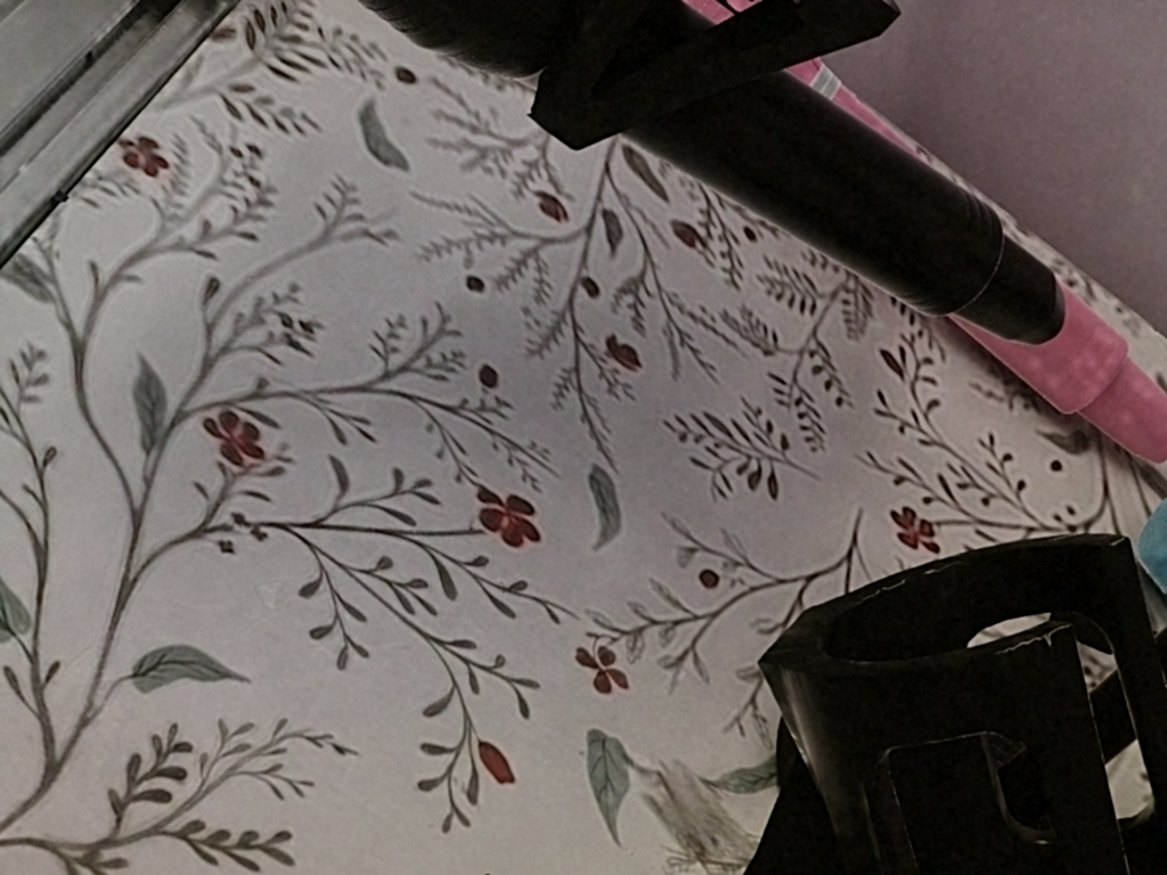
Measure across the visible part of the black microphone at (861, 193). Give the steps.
Physical span ~ 3.2 cm
Endpoints: (825, 256), (892, 141)
Span in the image = sqrt((892 - 825)**2 + (256 - 141)**2) = 133 px
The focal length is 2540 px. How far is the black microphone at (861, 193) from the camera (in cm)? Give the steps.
Distance = focal length * physical span / span in the image = 2540 * 3.2 / 133 = 61.1 cm
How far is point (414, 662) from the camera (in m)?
0.57
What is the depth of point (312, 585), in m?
0.57
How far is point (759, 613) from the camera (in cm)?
66.8
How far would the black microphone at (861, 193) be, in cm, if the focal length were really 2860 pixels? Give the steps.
Distance = focal length * physical span / span in the image = 2860 * 3.2 / 133 = 68.8 cm
